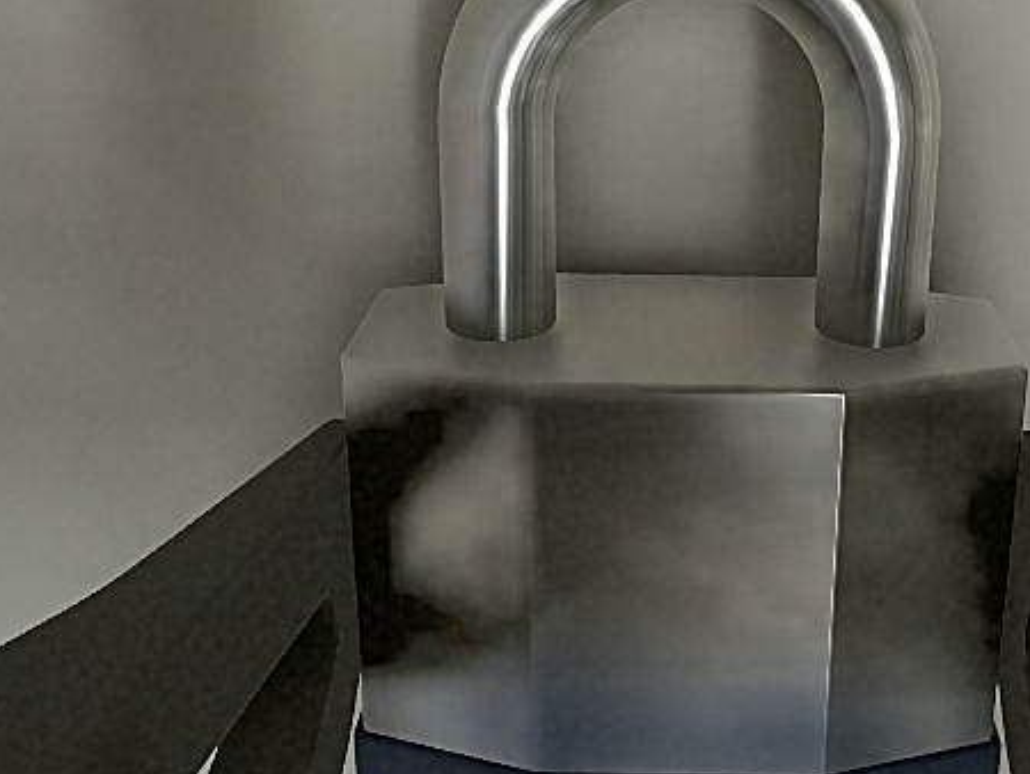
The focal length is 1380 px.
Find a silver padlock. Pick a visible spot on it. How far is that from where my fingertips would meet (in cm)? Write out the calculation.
Where the fingertips would meet: at (683, 480), depth ≈ 11.8 cm
Silver padlock: at (692, 495), depth ≈ 10.4 cm
Forward = object depth - fingertip depth = 10.4 - 11.8 = -1.4 cm
Right of the fingertips ≈ 0.1 cm
Down from the fingertips ≈ -0.2 cm
Straight-line distance = sqrt(forward^2 + right^2 + down^2) = sqrt((-1.4)^2 + 0.1^2 + (-0.2)^2) = 1.4 cm
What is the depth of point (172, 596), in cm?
8.0
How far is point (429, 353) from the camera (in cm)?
10.6
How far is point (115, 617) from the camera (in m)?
0.078
